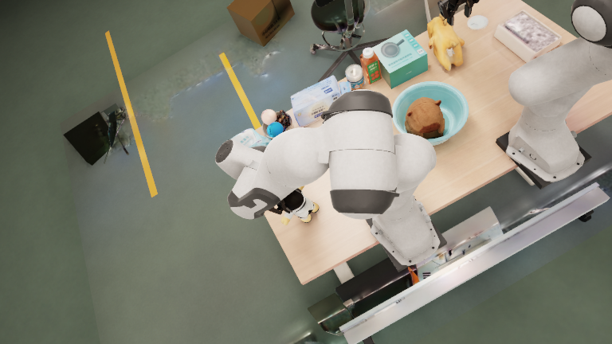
Which lies at the greater depth: the yellow animal toy at (443, 45) or the brown plush toy at (427, 123)? Tell me briefly.

The more distant is the yellow animal toy.

Which lies at the greater depth: the teal cardboard box at (398, 55) or the swivel chair at (342, 16)? Tell me briefly.

The more distant is the swivel chair.

Which lies at the greater depth: the white box at (501, 35) or the surface at (559, 117)? Tell me briefly.

The more distant is the white box at (501, 35).

Which lies at the greater depth: the mottled rectangular block at (519, 24) or the surface at (411, 142)? Tell me briefly.

The more distant is the mottled rectangular block at (519, 24).

Which lies at the greater depth: the surface at (590, 216) or the surface at (381, 212)? Tell me briefly.

The more distant is the surface at (590, 216).

Which lies at the greater depth: the surface at (253, 158) or the surface at (361, 136)? Tell me briefly.

The more distant is the surface at (253, 158).

the depth at the surface at (534, 73)? Tell me briefly.

Roughly 0.94 m from the viewpoint.

